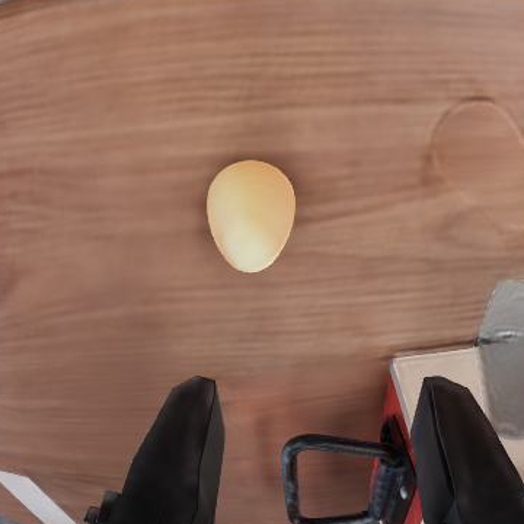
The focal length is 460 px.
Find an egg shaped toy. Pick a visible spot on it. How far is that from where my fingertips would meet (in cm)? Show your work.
Where the fingertips would meet: at (318, 409), depth ≈ 11.3 cm
Egg shaped toy: at (237, 224), depth ≈ 14.5 cm
Ahead = object depth - fingertip depth = 14.5 - 11.3 = 3.2 cm
Right of the fingertips ≈ -2.5 cm
Down from the fingertips ≈ -4.8 cm
Distance = sqrt(ahead^2 + right^2 + down^2) = sqrt(3.2^2 + (-2.5)^2 + (-4.8)^2) = 6.3 cm
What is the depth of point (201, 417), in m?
0.10
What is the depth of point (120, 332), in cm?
20.6
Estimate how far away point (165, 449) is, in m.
0.09
